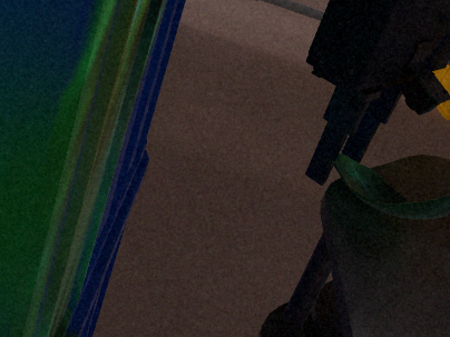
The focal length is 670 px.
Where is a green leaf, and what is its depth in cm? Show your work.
Position in the image: (378, 199)
Edges: (338, 173), (448, 214)
Span in the image = √((448 − 338)² + (214 − 173)²) = 117 px
True span ≈ 8.7 cm
Depth = focal length × true span ÷ span in the image = 670 × 8.7 ÷ 117 = 49.8 cm
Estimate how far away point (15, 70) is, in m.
0.19
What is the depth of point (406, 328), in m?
0.39
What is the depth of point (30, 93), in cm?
19.7
